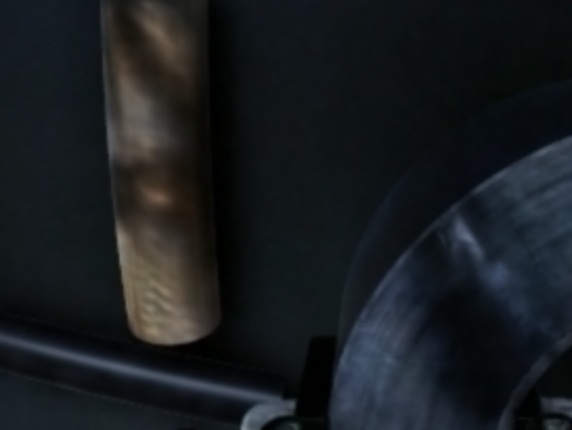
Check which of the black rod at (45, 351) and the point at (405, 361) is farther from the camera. The black rod at (45, 351).
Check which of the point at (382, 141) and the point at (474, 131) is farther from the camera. The point at (382, 141).
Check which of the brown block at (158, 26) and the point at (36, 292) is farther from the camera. The point at (36, 292).
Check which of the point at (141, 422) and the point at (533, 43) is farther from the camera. The point at (141, 422).
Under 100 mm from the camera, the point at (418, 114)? No.
